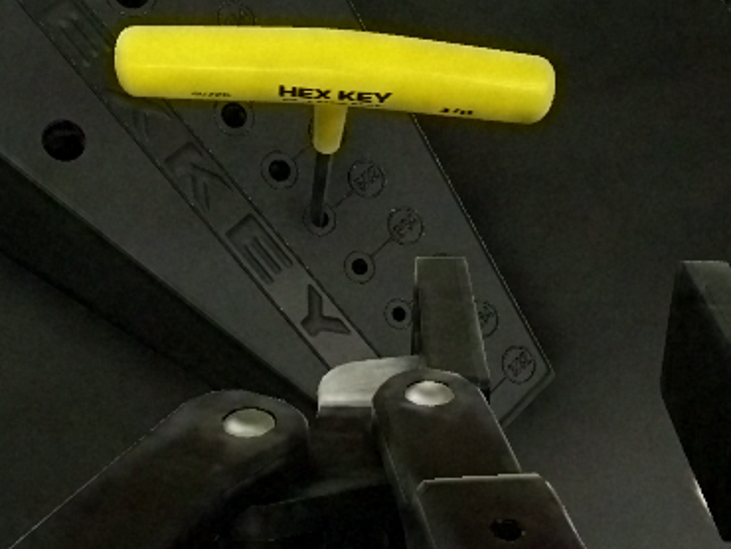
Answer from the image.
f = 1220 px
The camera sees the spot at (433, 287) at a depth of 15.6 cm.
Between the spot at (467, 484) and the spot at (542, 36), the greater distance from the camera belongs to the spot at (542, 36).
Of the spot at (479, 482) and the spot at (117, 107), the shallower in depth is the spot at (479, 482).
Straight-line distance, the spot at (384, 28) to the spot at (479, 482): 27.8 cm.
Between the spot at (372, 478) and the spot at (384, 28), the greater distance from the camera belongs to the spot at (384, 28).
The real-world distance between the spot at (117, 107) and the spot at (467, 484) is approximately 21.7 cm.
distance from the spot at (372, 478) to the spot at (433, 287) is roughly 4.0 cm
